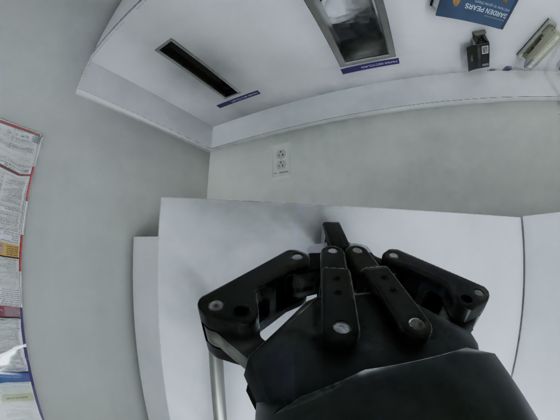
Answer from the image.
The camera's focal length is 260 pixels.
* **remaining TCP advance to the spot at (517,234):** 70 mm
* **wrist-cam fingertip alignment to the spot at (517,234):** Right: 294 mm and down: 43 mm
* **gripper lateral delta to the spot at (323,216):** Left: 3 mm
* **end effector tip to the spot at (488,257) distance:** 213 mm
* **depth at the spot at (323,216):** 178 mm
